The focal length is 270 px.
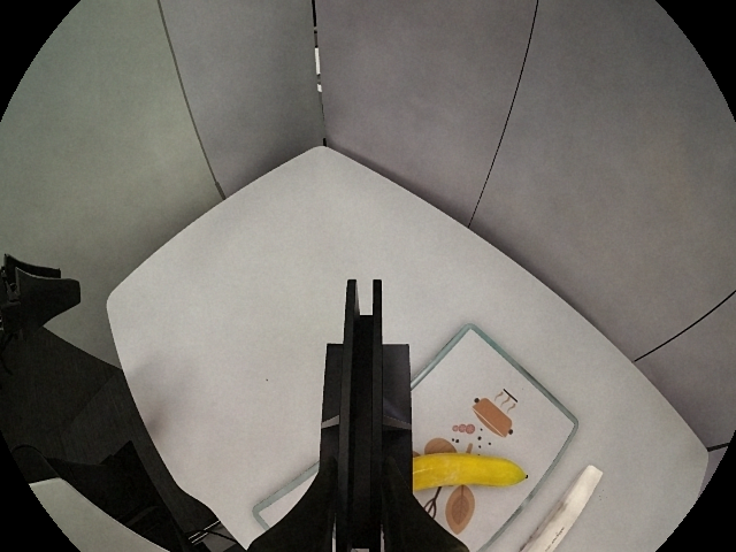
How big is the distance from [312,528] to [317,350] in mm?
275

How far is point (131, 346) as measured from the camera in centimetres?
32.4

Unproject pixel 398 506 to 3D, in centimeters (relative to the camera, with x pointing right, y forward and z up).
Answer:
(1.1, 7.6, -8.5)

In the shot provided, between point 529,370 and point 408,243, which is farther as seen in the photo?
point 408,243

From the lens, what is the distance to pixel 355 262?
1.324 ft

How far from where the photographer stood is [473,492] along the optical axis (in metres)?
0.224

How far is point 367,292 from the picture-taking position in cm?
37.7

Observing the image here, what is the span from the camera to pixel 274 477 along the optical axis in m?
0.246

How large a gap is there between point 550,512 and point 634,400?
0.748 feet

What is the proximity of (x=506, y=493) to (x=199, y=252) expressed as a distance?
581mm

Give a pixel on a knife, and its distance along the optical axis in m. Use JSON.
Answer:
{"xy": [561, 513], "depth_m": 0.192}

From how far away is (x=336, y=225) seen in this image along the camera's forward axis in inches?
17.46

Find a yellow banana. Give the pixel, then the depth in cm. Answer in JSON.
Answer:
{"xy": [488, 472], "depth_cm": 21.1}

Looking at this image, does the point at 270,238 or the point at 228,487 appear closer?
the point at 228,487

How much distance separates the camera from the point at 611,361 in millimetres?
300

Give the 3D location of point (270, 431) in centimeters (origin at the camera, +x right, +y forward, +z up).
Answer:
(-11.5, 27.6, -18.5)

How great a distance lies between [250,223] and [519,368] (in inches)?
18.89

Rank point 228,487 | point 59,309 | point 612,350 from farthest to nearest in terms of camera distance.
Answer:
1. point 612,350
2. point 228,487
3. point 59,309

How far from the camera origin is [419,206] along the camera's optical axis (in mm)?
467
